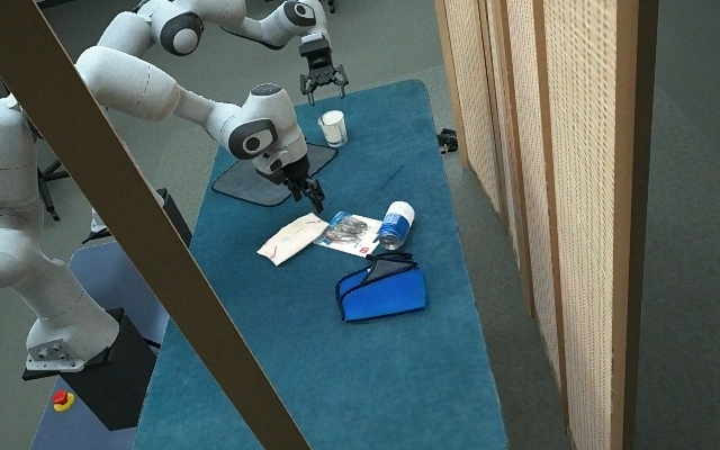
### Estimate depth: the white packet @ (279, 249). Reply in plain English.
The range from the camera to the white packet @ (279, 249) is 5.1ft.

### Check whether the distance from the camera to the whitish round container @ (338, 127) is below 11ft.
Yes

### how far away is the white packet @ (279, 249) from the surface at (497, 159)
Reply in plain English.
Going straight from the surface at (497, 159) to the white packet @ (279, 249) covers 3.3ft.

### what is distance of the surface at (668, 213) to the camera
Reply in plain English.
The z-distance from the camera to the surface at (668, 213) is 7.7ft.

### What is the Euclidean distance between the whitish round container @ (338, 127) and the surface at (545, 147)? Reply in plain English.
The distance separating the whitish round container @ (338, 127) and the surface at (545, 147) is roughly 2.6ft.

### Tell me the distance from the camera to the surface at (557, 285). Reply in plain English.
Looking through the camera, the surface at (557, 285) is about 4.6ft away.

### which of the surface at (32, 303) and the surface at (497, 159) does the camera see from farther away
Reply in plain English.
Comparing the surface at (497, 159) and the surface at (32, 303), the more distant object is the surface at (497, 159).

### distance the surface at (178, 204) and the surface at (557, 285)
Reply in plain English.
The 3D distance between the surface at (178, 204) and the surface at (557, 285) comes to 7.5ft.

